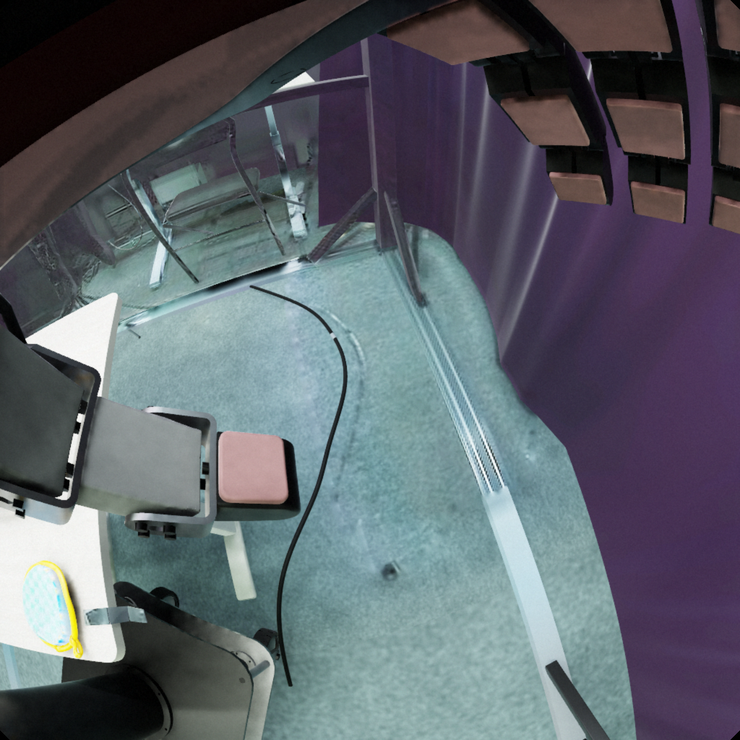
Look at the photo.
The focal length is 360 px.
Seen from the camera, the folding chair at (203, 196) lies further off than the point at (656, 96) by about 47 in.
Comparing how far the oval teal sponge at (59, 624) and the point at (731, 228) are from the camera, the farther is the oval teal sponge at (59, 624).
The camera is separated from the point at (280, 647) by 30 in.
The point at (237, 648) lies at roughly 25 in from the camera.
